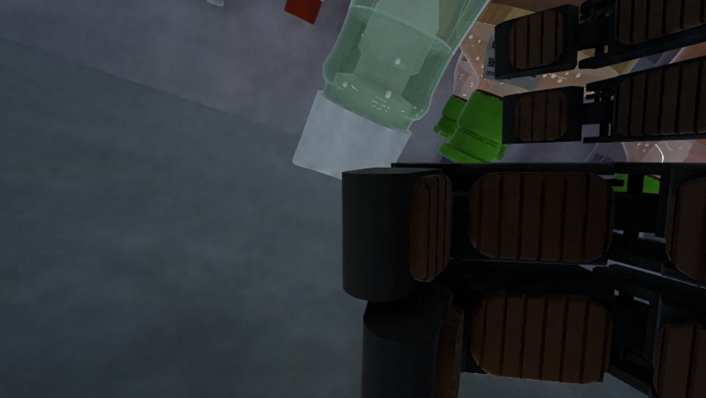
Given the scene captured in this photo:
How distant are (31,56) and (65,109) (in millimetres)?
123

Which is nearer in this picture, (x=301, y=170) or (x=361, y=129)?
(x=361, y=129)

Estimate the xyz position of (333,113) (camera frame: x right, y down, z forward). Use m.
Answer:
(-0.008, -0.031, 0.107)

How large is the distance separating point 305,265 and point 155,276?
67 mm

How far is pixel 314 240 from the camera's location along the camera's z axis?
0.577ft

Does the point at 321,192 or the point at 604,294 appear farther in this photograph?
the point at 321,192

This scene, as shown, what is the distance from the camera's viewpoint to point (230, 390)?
87 mm

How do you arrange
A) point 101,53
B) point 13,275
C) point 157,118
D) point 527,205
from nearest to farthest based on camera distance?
point 527,205
point 13,275
point 157,118
point 101,53

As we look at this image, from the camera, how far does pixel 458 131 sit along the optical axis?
0.577 feet

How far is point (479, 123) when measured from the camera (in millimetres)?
164

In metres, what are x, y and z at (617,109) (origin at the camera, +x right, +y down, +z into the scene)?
(0.081, -0.028, 0.098)

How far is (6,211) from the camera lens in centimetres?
10.0

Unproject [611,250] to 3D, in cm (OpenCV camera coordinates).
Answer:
(5.5, 1.1, 7.0)

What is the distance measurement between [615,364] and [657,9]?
0.090 m

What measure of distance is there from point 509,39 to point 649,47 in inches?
1.52

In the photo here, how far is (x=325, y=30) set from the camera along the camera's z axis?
0.323 meters

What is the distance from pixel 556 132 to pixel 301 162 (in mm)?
94

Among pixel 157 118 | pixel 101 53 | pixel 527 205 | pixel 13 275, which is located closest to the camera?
pixel 527 205

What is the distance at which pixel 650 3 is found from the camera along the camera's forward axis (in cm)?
8.5

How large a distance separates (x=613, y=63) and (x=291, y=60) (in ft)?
0.967

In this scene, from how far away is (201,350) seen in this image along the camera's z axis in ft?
0.303

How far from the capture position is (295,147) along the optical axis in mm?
319

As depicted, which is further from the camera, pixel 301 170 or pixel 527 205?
pixel 301 170
